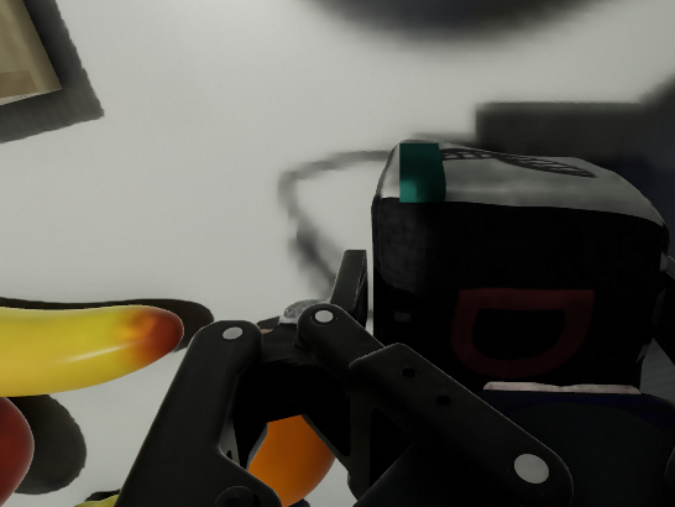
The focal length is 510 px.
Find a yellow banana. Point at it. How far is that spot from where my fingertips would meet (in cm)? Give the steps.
Where the fingertips would meet: pixel (495, 260), depth ≈ 17.1 cm
Yellow banana: pixel (106, 344), depth ≈ 20.4 cm
Ahead = object depth - fingertip depth = 20.4 - 17.1 = 3.3 cm
Right of the fingertips ≈ -14.9 cm
Down from the fingertips ≈ 3.7 cm
Distance = √(ahead² + right² + down²) = √(3.3² + (-14.9)² + 3.7²) = 15.7 cm
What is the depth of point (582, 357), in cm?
14.8
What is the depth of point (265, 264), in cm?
22.9
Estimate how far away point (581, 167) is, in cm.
17.1
